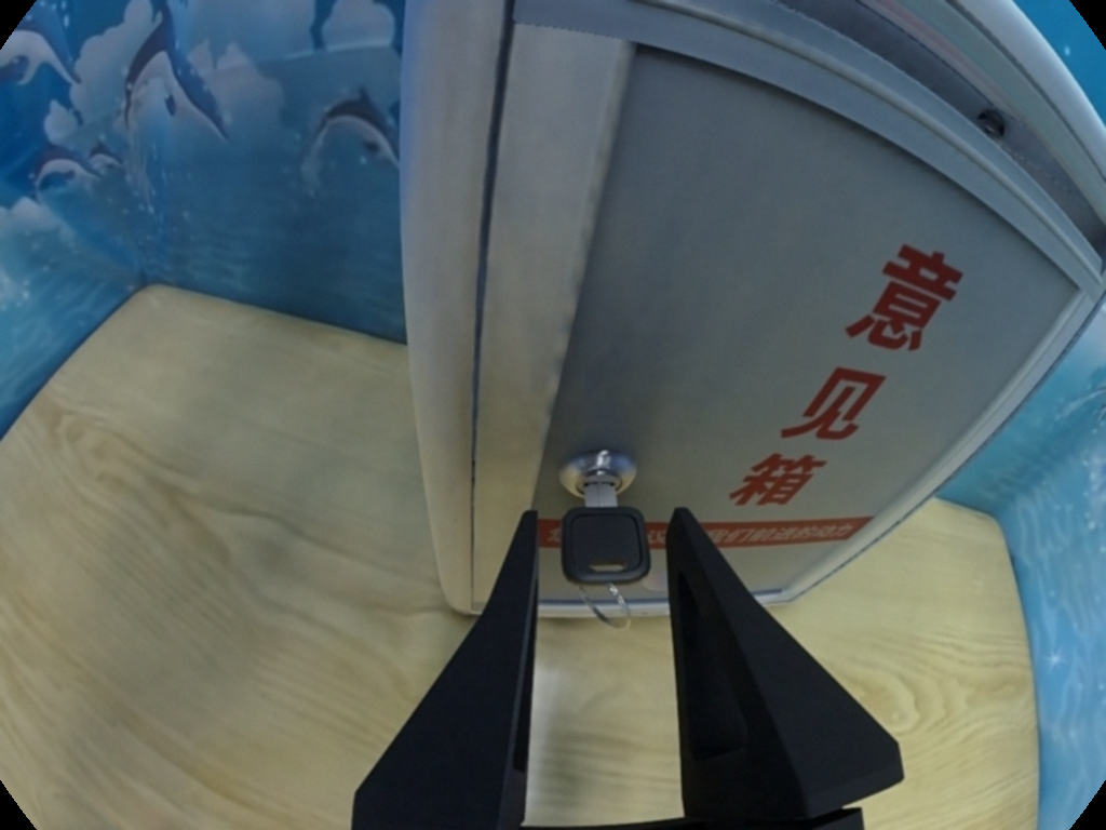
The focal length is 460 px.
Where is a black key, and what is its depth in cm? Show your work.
Location: (604, 538)
Opposite edges: (560, 556), (649, 556)
Apparent size = 649 − 560 = 89 px
Actual size ≈ 2.1 cm
Distance = focal length × actual size / apparent size = 460 × 2.1 / 89 = 10.9 cm
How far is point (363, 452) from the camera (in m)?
0.28
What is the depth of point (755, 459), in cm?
12.0
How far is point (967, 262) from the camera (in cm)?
6.8
